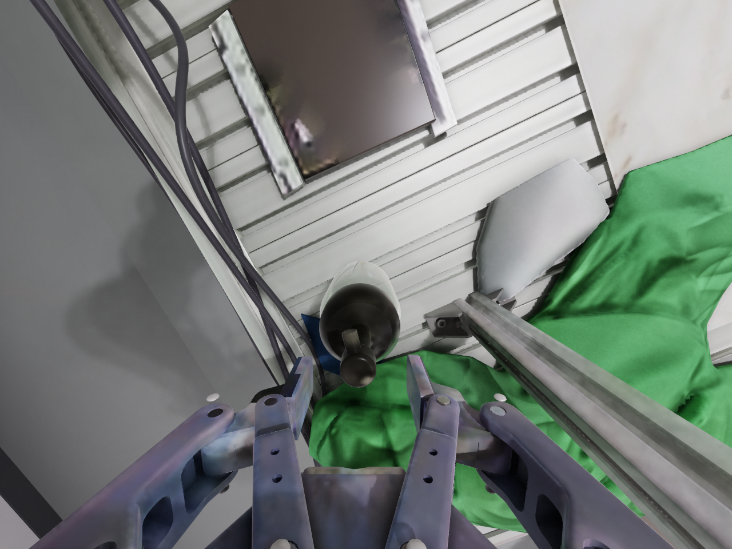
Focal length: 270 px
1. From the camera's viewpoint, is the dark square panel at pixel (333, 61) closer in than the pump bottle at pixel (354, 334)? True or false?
false
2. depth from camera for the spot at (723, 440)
295mm
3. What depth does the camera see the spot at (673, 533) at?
95mm
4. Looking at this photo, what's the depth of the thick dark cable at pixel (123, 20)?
183mm
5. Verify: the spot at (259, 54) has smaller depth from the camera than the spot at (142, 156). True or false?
true
